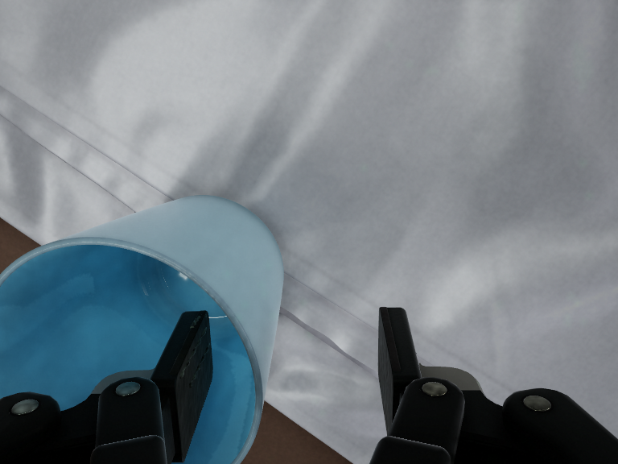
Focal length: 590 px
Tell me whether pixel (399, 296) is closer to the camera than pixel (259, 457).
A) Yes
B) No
A
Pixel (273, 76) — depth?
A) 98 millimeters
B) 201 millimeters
B
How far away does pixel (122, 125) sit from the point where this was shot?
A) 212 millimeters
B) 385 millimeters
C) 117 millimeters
A
